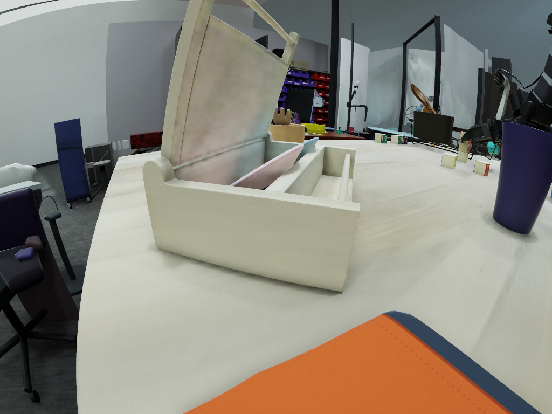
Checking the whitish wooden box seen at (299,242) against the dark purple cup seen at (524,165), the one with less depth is the whitish wooden box.
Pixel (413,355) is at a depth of 0.049 m.
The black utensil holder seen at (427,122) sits 0.695 m from the camera.
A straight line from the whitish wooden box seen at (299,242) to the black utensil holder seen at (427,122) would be 0.833 m long.
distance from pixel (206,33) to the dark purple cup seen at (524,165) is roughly 0.268 m
